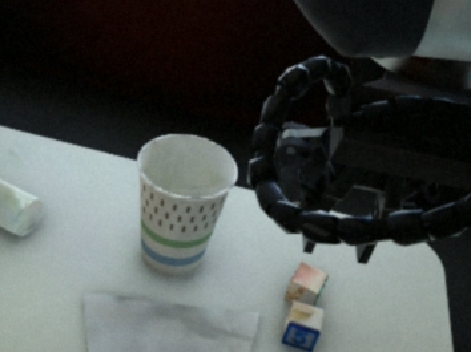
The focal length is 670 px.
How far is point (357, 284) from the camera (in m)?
0.66
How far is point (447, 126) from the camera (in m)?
0.35
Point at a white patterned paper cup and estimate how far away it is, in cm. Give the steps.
Position in the image: (189, 193)
Opposite edges: (186, 134), (192, 272)
Size in pixels = sqrt((192 - 186)^2 + (272 - 134)^2) = 138 px
Actual size ≈ 13.0 cm
Distance = focal length * actual size / size in pixels = 670 * 13.0 / 138 = 63.1 cm
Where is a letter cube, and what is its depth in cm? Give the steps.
Position in the image: (300, 331)
Opposite edges: (296, 347), (309, 304)
Size in pixels = sqrt((309 - 296)^2 + (347 - 304)^2) = 45 px
Actual size ≈ 3.9 cm
Distance = focal length * actual size / size in pixels = 670 * 3.9 / 45 = 58.1 cm
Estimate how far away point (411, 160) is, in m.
0.34
